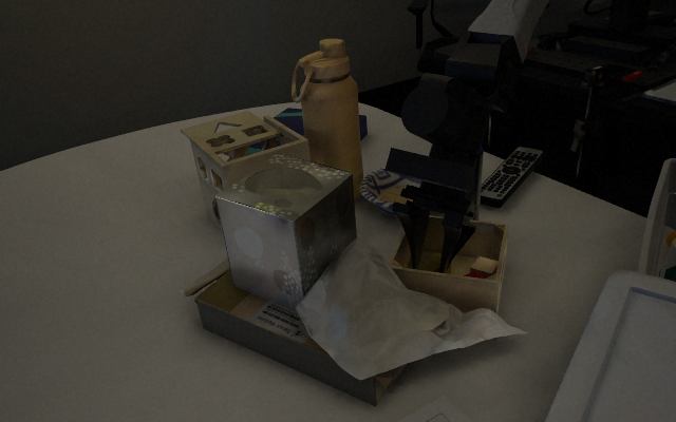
(1) What distance separates pixel (297, 275) from the camera? Report lengths in centimeters. Answer in JSON.
Solution: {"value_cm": 62.0}
(2) What's the camera's distance to the cardboard box near (270, 331)? Report lengths in centimeters. Answer in JSON.
Solution: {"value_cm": 63.3}
(3) Relative to the camera, is pixel (402, 413) nearer than the remote control near (494, 191)? Answer in JSON.
Solution: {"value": true}
(4) Need depth of the silver tissue box near (289, 223) from the camera. Report lengths in centimeters. Answer in JSON.
Solution: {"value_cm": 58.1}
(5) Depth reading at the crumpled sheet near (356, 327)? Report lengths in centimeters. Answer in JSON.
Solution: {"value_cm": 61.2}
